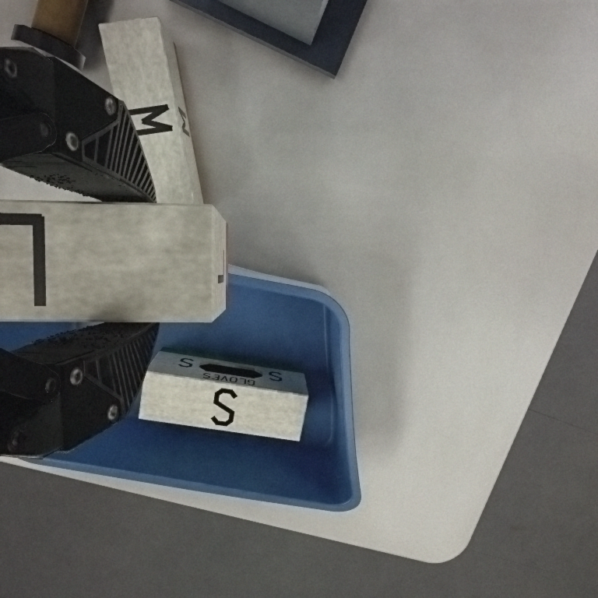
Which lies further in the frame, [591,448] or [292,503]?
[591,448]

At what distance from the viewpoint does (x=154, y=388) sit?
389mm

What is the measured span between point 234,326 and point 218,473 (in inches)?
5.27

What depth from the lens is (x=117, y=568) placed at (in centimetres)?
138.0

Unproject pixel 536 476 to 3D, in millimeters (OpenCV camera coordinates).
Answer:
(729, 547, 1426)

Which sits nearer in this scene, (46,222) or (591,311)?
(46,222)

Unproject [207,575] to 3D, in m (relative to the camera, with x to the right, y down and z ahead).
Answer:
(-0.278, 0.841, 1.409)

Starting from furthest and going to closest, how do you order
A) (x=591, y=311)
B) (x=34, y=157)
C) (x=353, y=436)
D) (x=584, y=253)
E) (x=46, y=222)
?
(x=591, y=311)
(x=584, y=253)
(x=353, y=436)
(x=46, y=222)
(x=34, y=157)

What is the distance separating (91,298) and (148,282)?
0.02 metres

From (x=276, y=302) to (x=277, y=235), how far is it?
0.210 feet

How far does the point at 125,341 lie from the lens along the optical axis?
0.515 ft

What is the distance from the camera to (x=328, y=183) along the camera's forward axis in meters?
0.43

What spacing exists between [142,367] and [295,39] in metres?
0.34

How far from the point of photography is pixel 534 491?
143.6 centimetres

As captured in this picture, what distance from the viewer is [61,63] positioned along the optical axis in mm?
121

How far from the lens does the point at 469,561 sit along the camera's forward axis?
1470 millimetres

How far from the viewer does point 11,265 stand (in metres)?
0.17

